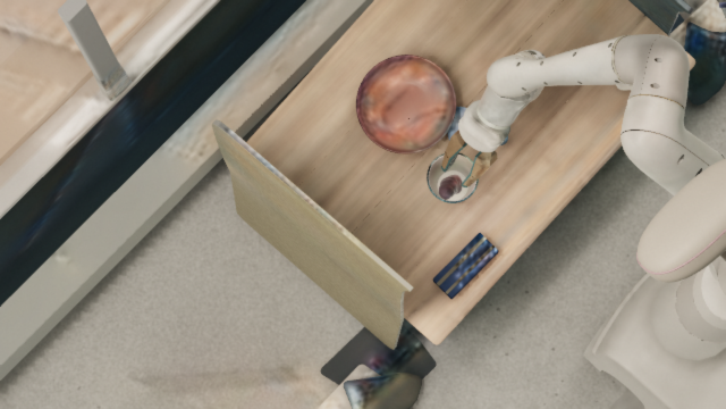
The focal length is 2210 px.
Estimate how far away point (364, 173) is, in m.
4.600
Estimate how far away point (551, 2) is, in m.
4.629
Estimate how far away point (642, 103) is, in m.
3.912
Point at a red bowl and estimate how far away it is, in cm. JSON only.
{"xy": [413, 102], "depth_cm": 460.6}
